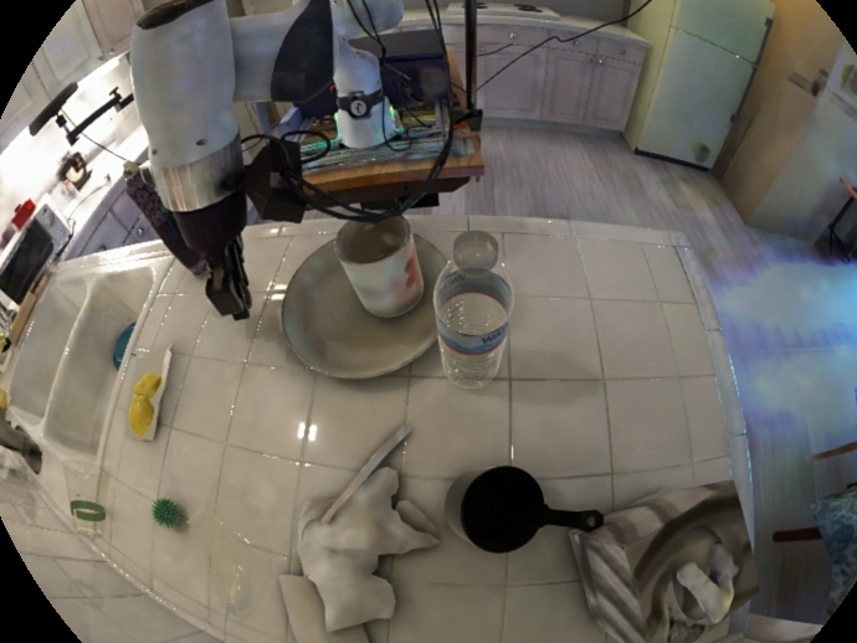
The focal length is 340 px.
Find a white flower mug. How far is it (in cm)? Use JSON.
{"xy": [378, 266], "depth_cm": 32.0}
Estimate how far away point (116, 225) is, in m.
0.844
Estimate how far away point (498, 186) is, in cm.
192.0
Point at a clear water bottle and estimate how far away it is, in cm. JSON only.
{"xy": [462, 298], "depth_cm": 22.4}
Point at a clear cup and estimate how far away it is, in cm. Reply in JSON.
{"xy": [103, 479], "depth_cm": 25.8}
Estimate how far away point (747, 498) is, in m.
0.253
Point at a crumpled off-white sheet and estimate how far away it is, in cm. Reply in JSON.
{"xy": [335, 549], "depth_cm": 25.5}
